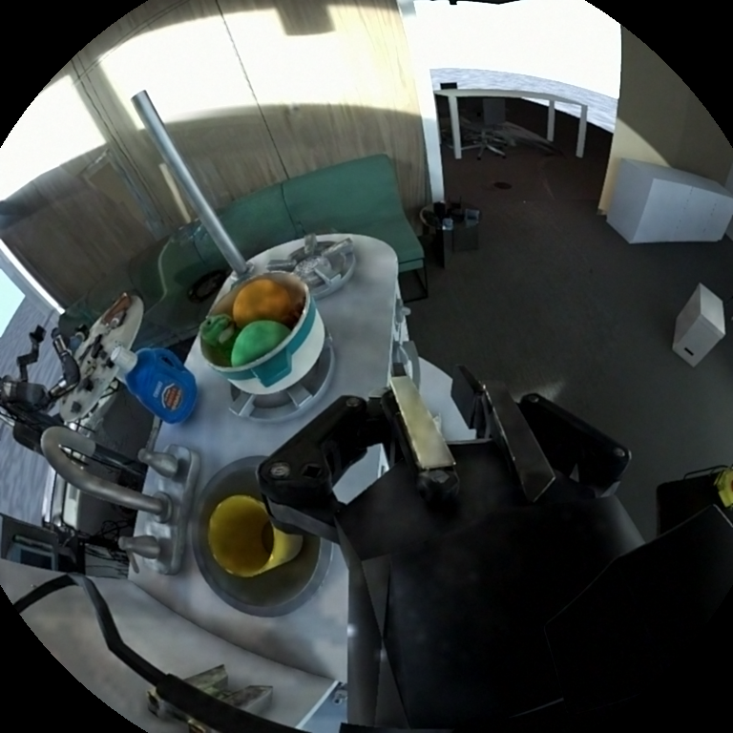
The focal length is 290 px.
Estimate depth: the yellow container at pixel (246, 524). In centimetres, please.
The camera is 26.8 centimetres from the yellow container at pixel (246, 524).

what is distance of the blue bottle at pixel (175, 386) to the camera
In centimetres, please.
The depth is 29.8 centimetres.

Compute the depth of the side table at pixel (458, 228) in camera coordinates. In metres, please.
It's roughly 1.761 metres from the lens.

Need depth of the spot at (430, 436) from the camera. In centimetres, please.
Somewhere near 8.4 centimetres.

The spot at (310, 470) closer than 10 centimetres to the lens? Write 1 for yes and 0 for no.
1

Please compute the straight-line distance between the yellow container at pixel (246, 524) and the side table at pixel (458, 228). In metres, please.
Somewhere around 1.998 metres.

